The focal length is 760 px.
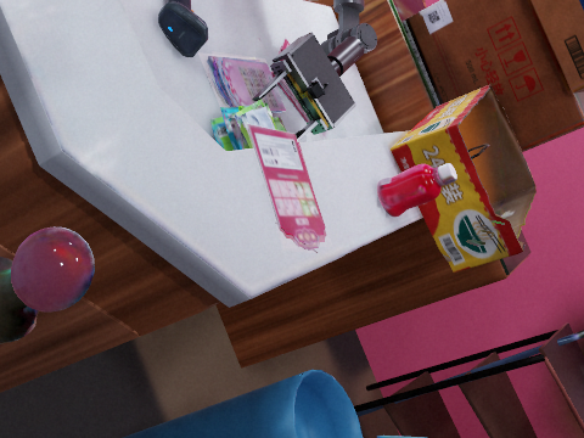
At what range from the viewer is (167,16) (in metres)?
1.28

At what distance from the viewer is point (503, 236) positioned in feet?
5.07

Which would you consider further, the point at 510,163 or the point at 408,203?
the point at 510,163

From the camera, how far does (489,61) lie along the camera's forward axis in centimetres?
192.8

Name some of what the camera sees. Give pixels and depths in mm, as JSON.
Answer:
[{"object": "red drink bottle", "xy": [398, 196], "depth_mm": 1401}, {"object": "red card packet", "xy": [281, 189], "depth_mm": 1122}, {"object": "black handheld barcode scanner", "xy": [195, 31], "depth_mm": 1276}, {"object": "yellow red cardboard box", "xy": [490, 157], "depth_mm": 1941}]

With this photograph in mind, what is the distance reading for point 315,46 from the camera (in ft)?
4.62

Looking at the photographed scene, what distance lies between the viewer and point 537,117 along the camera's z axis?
1.89 meters

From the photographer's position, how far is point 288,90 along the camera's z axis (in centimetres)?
161.4

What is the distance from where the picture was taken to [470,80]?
1.96m

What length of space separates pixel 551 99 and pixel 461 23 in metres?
0.30

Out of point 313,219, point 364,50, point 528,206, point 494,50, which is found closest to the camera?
point 313,219

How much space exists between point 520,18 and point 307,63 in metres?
0.76

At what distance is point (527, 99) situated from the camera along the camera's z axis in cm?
189.2

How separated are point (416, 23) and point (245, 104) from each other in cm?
80.0

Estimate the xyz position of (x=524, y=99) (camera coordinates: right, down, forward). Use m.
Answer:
(0.577, -0.297, 1.895)

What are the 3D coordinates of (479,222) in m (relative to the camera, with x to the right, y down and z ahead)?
(0.379, 0.006, 1.543)

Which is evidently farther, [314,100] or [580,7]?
[580,7]

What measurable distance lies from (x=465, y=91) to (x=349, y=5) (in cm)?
53.8
